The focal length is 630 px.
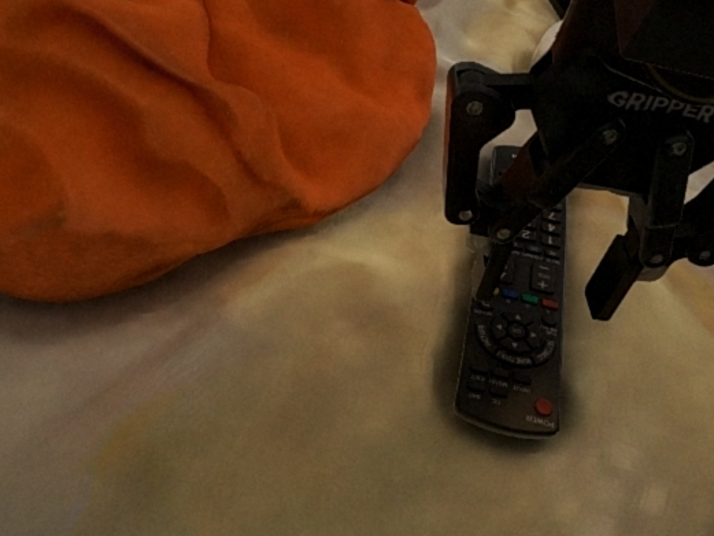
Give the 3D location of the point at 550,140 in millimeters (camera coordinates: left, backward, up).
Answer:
(-72, -234, 47)

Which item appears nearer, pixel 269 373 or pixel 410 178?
pixel 269 373

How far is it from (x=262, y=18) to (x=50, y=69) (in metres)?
0.116

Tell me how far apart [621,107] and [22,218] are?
0.235 m

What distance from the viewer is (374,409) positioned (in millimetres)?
282

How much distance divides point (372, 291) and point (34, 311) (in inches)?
6.41

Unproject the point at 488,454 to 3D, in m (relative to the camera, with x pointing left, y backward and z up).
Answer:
(-0.059, -0.282, -0.084)

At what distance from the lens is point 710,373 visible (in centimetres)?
32.8

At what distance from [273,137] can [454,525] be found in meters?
0.184

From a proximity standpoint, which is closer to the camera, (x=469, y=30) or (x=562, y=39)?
(x=562, y=39)

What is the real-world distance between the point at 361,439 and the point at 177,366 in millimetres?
86

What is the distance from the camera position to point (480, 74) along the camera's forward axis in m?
0.231

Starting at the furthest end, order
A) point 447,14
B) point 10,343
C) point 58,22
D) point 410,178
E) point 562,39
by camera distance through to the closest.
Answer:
point 447,14, point 410,178, point 10,343, point 58,22, point 562,39

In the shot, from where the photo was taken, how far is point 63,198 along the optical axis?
25.3 centimetres

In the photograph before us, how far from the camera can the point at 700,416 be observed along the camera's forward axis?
0.316m

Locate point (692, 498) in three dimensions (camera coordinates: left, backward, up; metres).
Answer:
(-0.158, -0.293, -0.108)

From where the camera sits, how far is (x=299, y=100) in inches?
12.51

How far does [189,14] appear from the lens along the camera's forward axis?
0.933ft

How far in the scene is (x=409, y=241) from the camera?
0.362 meters

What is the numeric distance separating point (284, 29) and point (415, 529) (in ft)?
0.840

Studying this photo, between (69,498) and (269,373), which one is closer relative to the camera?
(69,498)

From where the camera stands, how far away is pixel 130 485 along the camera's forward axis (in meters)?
0.239

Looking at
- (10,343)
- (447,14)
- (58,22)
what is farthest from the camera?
(447,14)
